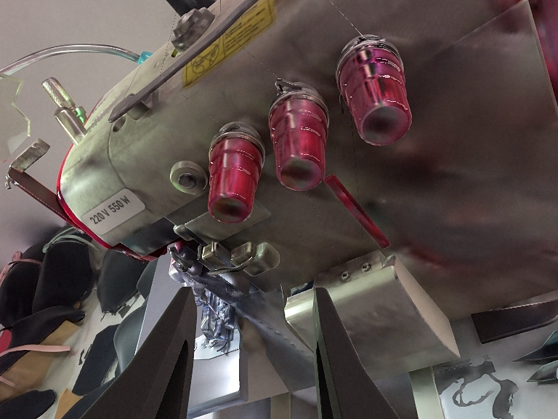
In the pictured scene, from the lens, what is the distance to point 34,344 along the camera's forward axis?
0.59 m

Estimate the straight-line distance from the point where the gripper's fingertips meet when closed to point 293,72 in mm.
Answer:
95

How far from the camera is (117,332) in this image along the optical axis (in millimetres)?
473

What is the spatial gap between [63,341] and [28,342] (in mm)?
45

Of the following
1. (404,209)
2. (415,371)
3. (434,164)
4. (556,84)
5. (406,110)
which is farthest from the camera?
(415,371)

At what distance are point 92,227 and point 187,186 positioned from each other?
0.07 meters

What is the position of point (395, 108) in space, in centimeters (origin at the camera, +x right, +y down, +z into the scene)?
(3.6, -3.1, 12.7)

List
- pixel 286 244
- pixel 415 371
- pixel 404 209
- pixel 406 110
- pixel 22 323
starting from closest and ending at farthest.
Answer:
pixel 406 110 < pixel 404 209 < pixel 286 244 < pixel 415 371 < pixel 22 323

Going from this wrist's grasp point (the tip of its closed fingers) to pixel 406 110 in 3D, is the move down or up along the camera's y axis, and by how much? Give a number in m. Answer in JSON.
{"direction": "up", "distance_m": 0.058}

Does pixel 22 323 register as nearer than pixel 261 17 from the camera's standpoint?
No

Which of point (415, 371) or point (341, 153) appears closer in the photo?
point (341, 153)

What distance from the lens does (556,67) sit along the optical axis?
0.16m

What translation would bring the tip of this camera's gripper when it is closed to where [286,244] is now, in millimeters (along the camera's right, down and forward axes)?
(12, -7, 115)

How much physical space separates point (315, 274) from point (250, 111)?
123mm

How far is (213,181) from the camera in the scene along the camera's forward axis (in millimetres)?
164

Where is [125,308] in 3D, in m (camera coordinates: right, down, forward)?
(-0.226, 0.146, 0.602)

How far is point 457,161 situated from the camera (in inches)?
7.79

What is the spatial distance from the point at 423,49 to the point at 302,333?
17.8cm

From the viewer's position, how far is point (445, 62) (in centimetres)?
16.2

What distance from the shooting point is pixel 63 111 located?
243mm

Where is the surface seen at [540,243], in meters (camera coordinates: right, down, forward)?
(0.153, 0.020, 0.239)

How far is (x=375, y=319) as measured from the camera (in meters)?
0.24

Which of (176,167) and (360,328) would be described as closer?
(176,167)

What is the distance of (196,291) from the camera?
0.886 ft

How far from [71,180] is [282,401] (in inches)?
9.67

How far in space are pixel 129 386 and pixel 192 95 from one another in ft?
0.44

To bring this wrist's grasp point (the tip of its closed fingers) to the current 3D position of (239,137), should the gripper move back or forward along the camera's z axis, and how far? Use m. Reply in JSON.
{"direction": "forward", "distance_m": 0.047}
